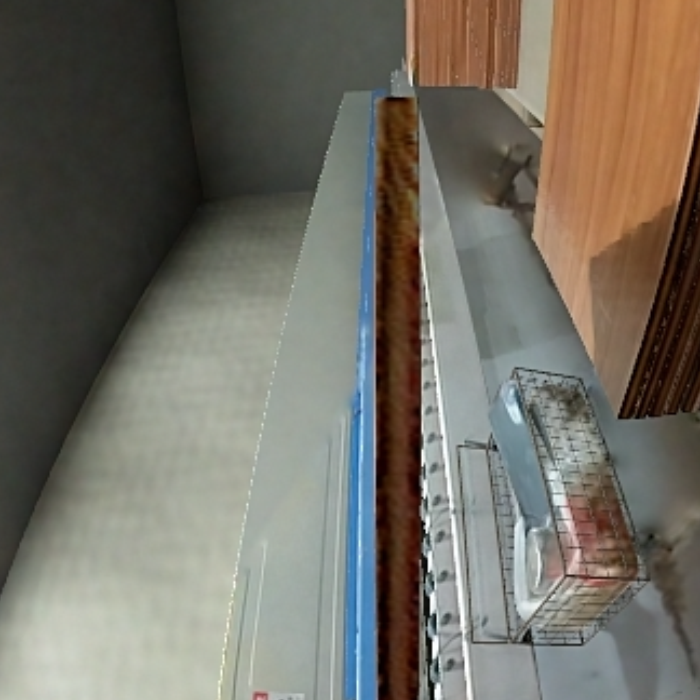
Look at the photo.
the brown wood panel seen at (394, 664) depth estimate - 10.2 centimetres
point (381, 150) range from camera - 11.0 centimetres
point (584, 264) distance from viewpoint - 33.7 centimetres
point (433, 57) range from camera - 97.2 centimetres
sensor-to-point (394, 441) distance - 10.5 centimetres
